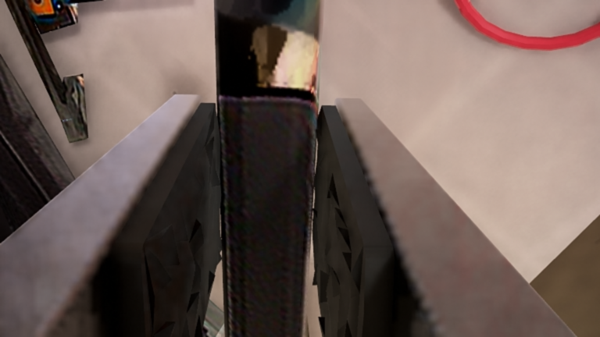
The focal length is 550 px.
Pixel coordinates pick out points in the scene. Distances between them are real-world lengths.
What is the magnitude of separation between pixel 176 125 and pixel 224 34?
0.049 ft

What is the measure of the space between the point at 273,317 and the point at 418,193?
48 mm

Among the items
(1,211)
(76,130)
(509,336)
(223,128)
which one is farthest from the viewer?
(76,130)

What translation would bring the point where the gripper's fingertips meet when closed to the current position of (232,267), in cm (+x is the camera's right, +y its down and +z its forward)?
(-0.6, 1.3, 0.3)

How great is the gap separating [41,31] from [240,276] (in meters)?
0.113

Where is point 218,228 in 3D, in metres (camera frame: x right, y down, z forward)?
(-0.012, 0.009, 0.079)

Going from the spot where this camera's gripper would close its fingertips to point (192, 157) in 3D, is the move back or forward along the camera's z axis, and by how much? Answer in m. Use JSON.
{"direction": "back", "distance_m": 0.025}

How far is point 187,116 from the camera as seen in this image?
0.216 ft

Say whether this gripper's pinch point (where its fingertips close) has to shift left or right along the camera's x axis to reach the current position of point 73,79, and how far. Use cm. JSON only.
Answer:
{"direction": "left", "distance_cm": 6.2}

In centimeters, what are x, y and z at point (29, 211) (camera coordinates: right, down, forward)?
(-6.3, 1.0, 12.8)

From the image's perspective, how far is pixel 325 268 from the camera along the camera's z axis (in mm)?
61

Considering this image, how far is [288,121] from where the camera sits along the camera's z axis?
71 millimetres

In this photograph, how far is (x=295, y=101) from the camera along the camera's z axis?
0.070 metres

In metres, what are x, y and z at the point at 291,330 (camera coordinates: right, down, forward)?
(-0.001, 0.026, 0.086)

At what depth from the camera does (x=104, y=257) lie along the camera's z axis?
0.113ft

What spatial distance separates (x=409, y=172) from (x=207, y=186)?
2.6cm

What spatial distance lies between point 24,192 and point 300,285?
0.077m

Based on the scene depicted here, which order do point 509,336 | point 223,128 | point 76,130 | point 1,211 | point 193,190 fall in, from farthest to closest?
1. point 76,130
2. point 1,211
3. point 223,128
4. point 193,190
5. point 509,336

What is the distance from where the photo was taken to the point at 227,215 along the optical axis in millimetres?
80

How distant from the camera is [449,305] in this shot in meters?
0.029

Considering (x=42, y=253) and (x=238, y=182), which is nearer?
(x=42, y=253)

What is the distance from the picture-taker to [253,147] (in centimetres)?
7.3

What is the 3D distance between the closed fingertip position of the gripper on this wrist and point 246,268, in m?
0.014

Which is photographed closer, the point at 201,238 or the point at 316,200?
the point at 201,238

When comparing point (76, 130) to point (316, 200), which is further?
point (76, 130)

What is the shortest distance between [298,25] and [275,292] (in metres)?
0.040

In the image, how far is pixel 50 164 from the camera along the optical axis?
0.415ft
